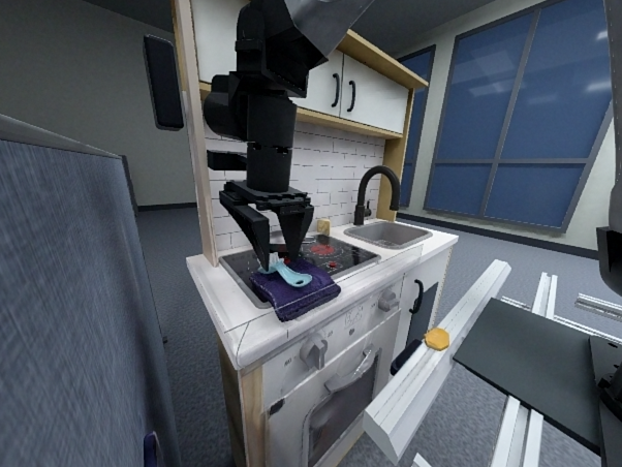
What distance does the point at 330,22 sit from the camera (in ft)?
0.60

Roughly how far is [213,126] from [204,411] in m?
0.91

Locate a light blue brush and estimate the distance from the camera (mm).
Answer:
(287,274), 300 mm

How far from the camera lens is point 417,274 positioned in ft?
1.57

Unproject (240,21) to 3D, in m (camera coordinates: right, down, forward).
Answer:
(-0.066, -0.202, 0.193)

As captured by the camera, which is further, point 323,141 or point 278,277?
point 323,141

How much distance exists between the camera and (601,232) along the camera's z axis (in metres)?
0.15

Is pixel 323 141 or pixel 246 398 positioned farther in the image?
pixel 323 141

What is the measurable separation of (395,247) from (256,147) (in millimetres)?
378

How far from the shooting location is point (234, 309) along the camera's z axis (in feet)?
0.88

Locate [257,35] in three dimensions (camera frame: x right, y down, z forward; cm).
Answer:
(-4.7, -18.2, 18.7)

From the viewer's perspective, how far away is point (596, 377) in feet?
0.56

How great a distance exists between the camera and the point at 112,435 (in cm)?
12.8

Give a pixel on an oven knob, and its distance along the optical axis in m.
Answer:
(317, 350), 0.265 m

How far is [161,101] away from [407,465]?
3.380 ft

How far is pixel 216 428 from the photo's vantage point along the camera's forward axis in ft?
2.24

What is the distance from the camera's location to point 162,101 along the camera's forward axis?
0.917 ft

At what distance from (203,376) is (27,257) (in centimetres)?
100.6

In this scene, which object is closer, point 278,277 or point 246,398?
point 246,398

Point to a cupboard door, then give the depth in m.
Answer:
[363, 84], 0.494 m
